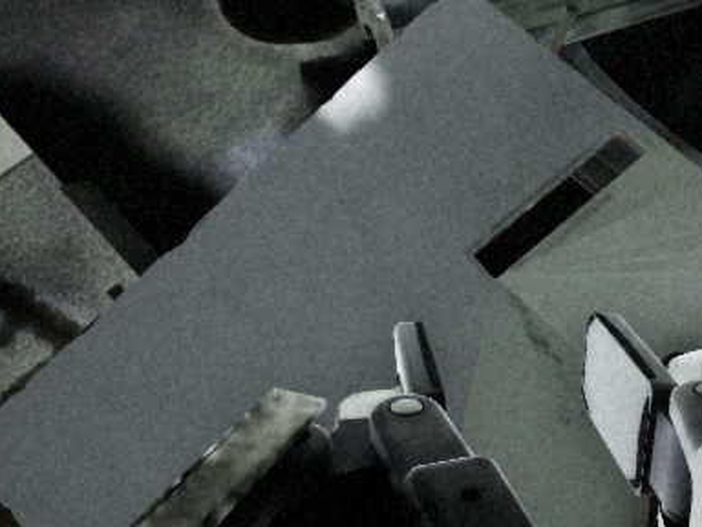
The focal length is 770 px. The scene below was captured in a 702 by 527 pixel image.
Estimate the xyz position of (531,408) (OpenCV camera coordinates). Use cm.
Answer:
(4.8, 3.9, 20.3)

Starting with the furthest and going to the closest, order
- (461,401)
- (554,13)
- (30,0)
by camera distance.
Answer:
(30,0)
(554,13)
(461,401)

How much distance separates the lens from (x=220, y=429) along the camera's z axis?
20.7 cm

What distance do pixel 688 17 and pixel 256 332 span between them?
24.5 cm

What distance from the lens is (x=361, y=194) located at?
0.223 m

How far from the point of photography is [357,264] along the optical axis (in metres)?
0.217

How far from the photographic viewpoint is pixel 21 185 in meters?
1.301

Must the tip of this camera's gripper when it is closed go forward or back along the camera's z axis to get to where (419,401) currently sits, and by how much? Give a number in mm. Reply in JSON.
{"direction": "back", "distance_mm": 45}

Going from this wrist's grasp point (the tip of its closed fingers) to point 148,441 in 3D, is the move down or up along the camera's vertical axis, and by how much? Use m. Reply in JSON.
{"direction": "down", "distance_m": 0.027}

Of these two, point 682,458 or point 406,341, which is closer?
point 682,458

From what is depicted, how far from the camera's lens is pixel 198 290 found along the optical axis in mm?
218

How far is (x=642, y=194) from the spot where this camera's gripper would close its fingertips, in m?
0.081

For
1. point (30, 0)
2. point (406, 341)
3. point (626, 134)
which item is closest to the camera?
point (406, 341)

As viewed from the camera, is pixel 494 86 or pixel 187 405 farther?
pixel 494 86

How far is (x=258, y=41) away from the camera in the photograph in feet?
1.081

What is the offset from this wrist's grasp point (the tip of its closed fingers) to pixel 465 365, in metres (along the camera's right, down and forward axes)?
(-0.003, 0.007, 0.039)

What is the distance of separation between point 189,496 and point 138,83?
0.852ft

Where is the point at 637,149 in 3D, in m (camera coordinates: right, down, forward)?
(0.086, -0.034, 0.226)

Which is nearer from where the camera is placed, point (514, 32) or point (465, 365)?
point (465, 365)

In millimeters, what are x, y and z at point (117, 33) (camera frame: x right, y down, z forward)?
(-99, -98, 332)

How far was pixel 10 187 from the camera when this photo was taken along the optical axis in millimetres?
1300

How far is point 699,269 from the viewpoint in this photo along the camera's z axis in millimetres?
211

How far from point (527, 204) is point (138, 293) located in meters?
0.114

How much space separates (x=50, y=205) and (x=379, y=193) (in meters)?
1.180

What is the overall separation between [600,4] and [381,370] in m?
0.169

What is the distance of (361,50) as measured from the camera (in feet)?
1.073

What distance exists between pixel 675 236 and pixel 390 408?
0.130 metres
